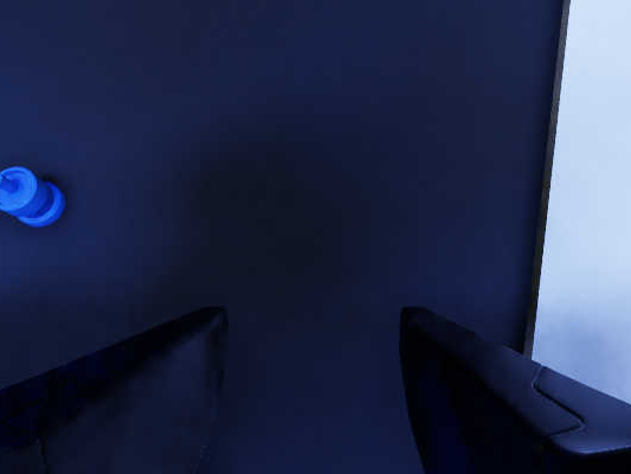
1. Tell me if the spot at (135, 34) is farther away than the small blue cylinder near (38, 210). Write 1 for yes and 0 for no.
1
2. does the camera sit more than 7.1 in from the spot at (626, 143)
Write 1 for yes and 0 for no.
0
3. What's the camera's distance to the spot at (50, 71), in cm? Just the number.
16.6
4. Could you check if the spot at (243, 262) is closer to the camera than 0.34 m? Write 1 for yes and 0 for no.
1
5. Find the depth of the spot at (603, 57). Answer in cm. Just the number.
15.4
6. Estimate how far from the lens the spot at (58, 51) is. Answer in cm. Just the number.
16.9
